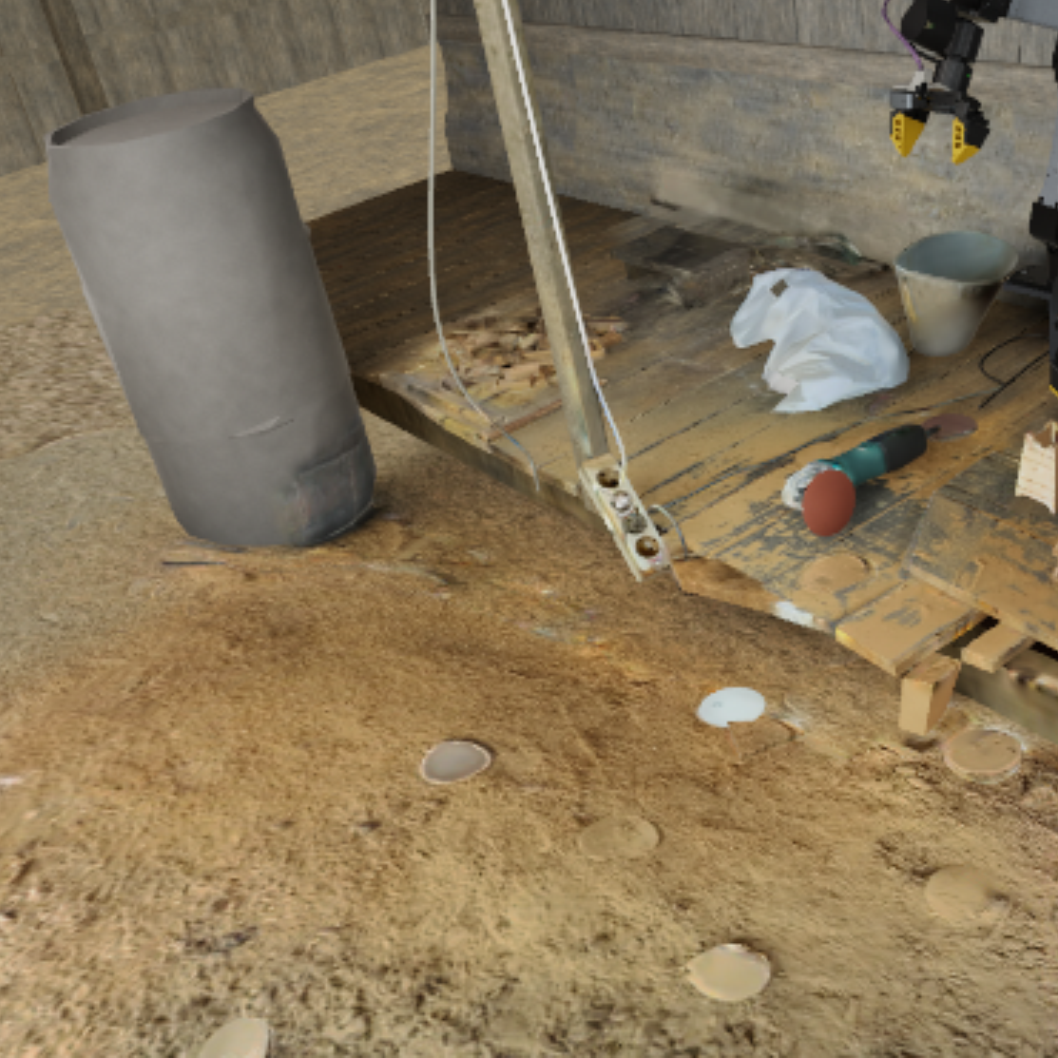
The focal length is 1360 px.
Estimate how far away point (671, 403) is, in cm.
264.0
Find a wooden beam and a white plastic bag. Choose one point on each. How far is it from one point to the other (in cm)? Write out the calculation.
Wooden beam: pixel (497, 41), depth ≈ 194.1 cm
White plastic bag: pixel (859, 360), depth ≈ 249.7 cm
Offset in the image plane ≈ 71.3 cm
Depth offset = 249.7 - 194.1 = 55.6 cm
Total distance = sqrt(offset in the image plane^2 + depth offset^2) = sqrt(71.3^2 + 55.6^2) = 90.4 cm
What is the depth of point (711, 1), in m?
3.182
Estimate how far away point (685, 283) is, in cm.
306.1
